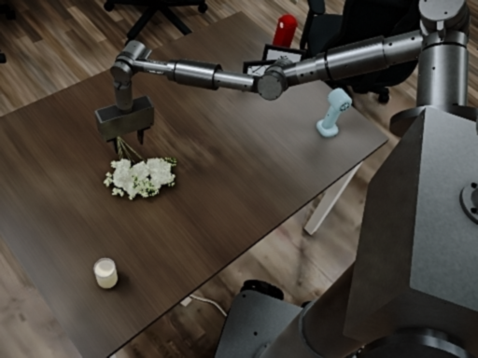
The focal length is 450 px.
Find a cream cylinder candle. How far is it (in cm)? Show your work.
Location: (109, 280)
Endpoints: (95, 275), (115, 271)
Apparent span = √((115 - 95)² + (275 - 271)²) = 20 px
Actual span ≈ 5.2 cm
Distance from the camera = focal length · actual span / apparent span = 450 · 5.2 / 20 = 117.0 cm
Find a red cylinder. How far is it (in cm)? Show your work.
Location: (284, 35)
Endpoints: (276, 28), (294, 32)
Apparent span = √((294 - 276)² + (32 - 28)²) = 18 px
Actual span ≈ 7.1 cm
Distance from the camera = focal length · actual span / apparent span = 450 · 7.1 / 18 = 177.5 cm
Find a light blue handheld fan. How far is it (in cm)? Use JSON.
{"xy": [327, 130], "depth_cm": 156.0}
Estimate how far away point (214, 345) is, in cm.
184.6
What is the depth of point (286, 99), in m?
1.630
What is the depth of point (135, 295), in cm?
116.9
